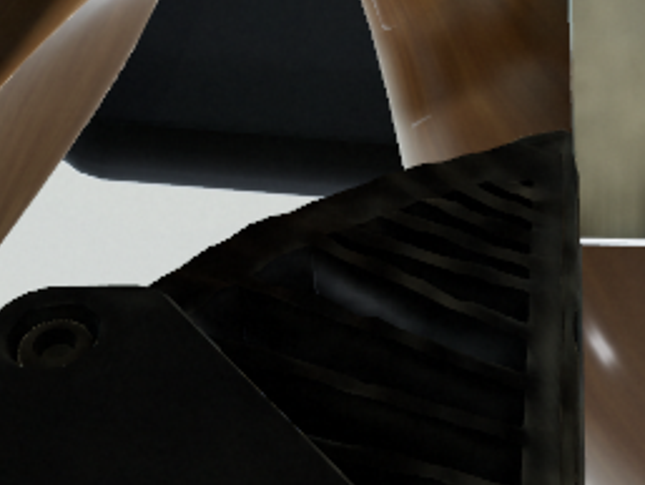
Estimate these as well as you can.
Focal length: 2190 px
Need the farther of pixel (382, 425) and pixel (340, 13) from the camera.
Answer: pixel (340, 13)
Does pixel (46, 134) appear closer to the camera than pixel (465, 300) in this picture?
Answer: no
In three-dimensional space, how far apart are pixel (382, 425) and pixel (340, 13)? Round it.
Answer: around 90 centimetres
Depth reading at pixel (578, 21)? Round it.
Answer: around 20 centimetres
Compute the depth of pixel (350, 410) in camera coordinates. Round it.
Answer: around 16 centimetres
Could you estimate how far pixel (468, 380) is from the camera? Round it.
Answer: around 17 centimetres
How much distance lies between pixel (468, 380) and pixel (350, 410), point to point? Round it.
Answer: around 1 centimetre
